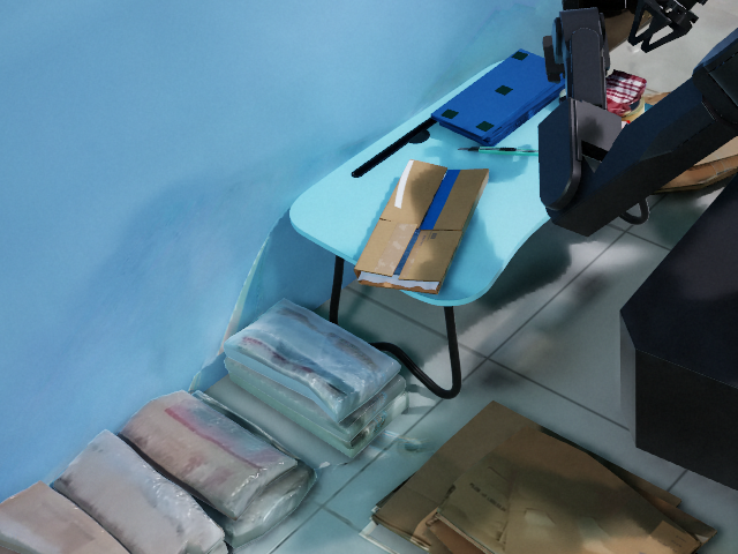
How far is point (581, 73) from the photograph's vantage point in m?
2.179

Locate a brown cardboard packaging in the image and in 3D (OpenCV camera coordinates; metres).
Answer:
(421, 266), at (0.081, -0.017, 2.286)

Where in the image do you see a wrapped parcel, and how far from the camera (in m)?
[334, 380], 2.349 m

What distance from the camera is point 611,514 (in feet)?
7.040

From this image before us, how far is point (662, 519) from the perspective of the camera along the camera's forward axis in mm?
2148

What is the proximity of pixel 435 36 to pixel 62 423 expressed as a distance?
926 mm

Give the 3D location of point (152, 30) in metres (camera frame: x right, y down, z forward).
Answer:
(-0.312, -0.355, 2.138)

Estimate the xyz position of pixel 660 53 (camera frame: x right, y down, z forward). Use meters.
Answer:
(0.622, -0.477, 3.164)

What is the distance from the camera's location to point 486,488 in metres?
2.186

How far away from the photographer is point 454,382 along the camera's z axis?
2.407 metres

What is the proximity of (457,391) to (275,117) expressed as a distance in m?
0.535

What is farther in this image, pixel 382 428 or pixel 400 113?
pixel 400 113

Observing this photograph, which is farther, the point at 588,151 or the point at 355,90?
the point at 355,90

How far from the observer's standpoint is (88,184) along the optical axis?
2166 millimetres

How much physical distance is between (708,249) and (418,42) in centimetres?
64.4

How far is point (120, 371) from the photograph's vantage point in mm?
2371

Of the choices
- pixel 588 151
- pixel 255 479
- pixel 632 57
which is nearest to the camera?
pixel 588 151

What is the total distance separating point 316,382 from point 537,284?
51.0 cm

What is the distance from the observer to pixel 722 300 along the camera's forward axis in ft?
7.166
